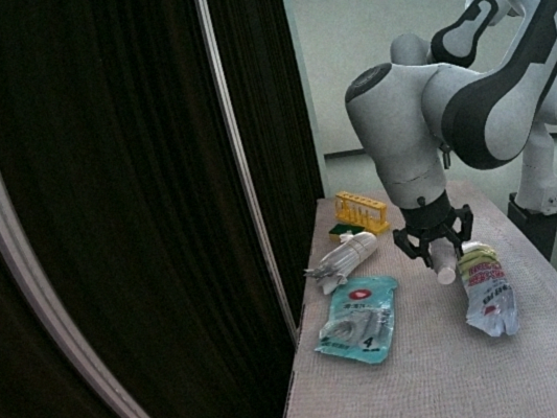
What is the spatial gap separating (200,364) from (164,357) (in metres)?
0.083

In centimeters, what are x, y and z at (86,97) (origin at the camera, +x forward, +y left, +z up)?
(30.6, 22.6, 13.3)

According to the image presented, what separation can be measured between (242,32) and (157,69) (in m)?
0.796

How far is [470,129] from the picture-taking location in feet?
0.811

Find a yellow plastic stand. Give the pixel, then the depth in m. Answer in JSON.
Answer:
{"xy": [374, 226], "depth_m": 0.939}

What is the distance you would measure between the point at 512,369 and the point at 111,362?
1.991 ft

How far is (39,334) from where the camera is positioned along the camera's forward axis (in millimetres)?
193

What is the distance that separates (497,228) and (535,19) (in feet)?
2.402

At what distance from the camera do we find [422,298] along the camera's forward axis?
616 millimetres

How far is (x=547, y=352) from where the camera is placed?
1.216 ft

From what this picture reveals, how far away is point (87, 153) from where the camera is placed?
1.013 ft

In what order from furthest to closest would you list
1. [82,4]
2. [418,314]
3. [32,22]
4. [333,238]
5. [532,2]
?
[333,238] > [418,314] > [82,4] > [32,22] > [532,2]

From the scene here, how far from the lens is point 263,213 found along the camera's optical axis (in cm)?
121.9

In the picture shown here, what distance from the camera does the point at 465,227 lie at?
0.423 m

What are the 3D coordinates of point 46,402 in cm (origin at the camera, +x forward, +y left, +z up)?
(15.8, 17.9, -13.7)

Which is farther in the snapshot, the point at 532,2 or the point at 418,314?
the point at 418,314

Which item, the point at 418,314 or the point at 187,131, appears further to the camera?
the point at 418,314

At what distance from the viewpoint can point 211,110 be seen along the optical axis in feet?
1.848
